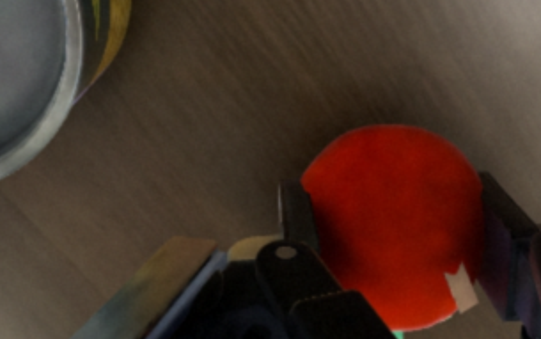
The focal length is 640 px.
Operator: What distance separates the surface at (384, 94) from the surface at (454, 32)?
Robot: ~2.5 cm
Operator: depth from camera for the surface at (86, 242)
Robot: ~19.1 cm
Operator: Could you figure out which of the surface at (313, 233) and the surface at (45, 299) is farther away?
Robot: The surface at (45, 299)
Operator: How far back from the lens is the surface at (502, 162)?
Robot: ~18.6 cm
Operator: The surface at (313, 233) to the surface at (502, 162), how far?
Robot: ~7.7 cm
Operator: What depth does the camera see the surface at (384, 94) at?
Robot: ~17.7 cm
